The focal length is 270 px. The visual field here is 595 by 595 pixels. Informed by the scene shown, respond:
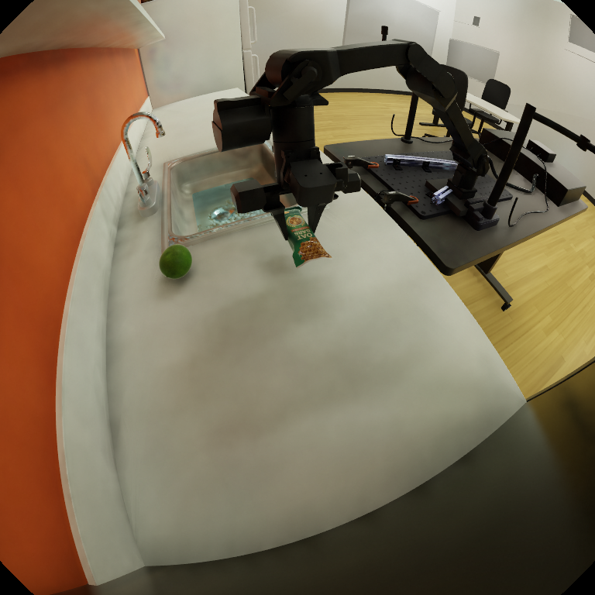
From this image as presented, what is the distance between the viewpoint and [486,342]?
37.1 cm

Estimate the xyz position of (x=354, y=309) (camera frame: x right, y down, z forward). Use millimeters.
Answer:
(88, 18, 415)

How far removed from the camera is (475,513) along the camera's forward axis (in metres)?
0.11

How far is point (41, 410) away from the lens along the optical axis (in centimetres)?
19.0

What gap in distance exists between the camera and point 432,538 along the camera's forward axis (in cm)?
11.2

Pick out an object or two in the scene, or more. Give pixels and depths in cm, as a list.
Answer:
- green lime (172, 265): 41.8 cm
- faucet spout (124, 127): 43.9 cm
- green bar (306, 240): 40.1 cm

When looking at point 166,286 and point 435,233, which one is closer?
point 166,286

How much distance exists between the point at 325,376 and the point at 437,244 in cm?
39.1

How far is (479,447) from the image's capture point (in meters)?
0.27

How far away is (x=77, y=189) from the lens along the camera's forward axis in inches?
15.45

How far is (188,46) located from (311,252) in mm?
1917

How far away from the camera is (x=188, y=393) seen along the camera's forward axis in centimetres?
33.9

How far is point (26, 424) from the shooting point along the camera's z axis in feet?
0.52

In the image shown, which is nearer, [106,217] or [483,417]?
[483,417]

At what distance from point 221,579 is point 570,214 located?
4.580 ft

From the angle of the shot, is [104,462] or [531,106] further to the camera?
[531,106]

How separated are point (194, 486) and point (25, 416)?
0.21m

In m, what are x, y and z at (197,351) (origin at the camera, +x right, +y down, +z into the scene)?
(-0.147, 0.079, 0.377)
